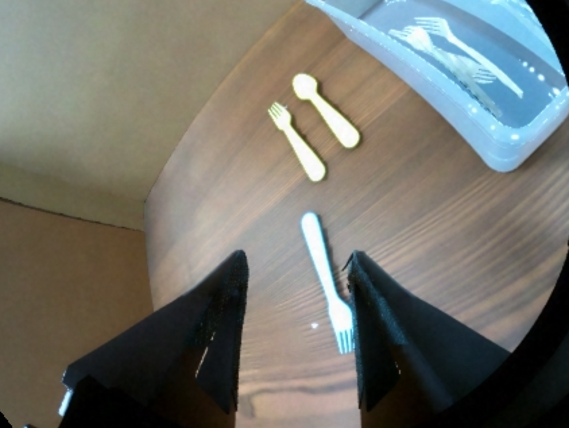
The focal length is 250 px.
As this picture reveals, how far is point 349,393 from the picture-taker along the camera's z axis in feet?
0.711

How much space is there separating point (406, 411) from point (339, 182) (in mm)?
251

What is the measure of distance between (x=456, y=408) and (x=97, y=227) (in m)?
0.799

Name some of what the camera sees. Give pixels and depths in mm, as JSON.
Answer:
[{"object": "light blue fork", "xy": [337, 305], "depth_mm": 242}, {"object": "yellow spoon", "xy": [336, 119], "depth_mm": 277}, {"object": "white fork", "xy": [465, 47], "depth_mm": 161}, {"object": "yellow fork", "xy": [304, 155], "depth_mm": 304}]

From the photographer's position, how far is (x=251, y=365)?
1.042ft

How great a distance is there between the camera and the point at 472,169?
0.583 ft

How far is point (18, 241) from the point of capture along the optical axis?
37.6cm

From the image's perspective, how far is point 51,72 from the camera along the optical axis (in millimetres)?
326

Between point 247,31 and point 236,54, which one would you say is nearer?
point 247,31

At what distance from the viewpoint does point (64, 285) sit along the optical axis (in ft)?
1.419

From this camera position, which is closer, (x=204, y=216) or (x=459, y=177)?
(x=459, y=177)

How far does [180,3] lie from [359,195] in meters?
0.493

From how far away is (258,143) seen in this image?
1.271ft

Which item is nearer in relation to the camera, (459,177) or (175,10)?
(459,177)

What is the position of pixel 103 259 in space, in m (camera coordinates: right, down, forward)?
(-0.488, 0.130, 0.556)

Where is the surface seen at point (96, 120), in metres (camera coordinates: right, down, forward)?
(-0.473, -0.220, 0.480)

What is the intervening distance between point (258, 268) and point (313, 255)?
10.0cm

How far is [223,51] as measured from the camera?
473 millimetres
